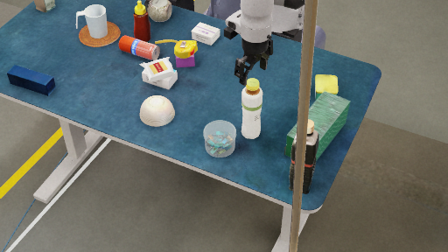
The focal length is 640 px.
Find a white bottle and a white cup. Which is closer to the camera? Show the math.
White bottle: pixel (250, 111), depth ≈ 194.7 cm
White cup: pixel (92, 12), depth ≈ 237.8 cm
Compare the depths: 194.7 < 237.8
Closer to the camera: white bottle
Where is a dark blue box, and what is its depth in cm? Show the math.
Location: (45, 81)
Opposite edges: (7, 72), (55, 87)
Span in the image = √((55 − 7)² + (87 − 72)²) = 50 px
Physical span ≈ 17.0 cm
Depth = focal length × physical span ÷ span in the image = 640 × 17.0 ÷ 50 = 217.6 cm
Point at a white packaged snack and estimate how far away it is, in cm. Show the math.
Location: (164, 71)
Opposite edges: (146, 72), (172, 66)
Span in the image = √((172 − 146)² + (72 − 66)²) = 27 px
Physical span ≈ 9.2 cm
Depth = focal length × physical span ÷ span in the image = 640 × 9.2 ÷ 27 = 218.1 cm
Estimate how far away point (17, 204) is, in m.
2.753
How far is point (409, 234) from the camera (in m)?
2.637
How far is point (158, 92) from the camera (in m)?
2.188
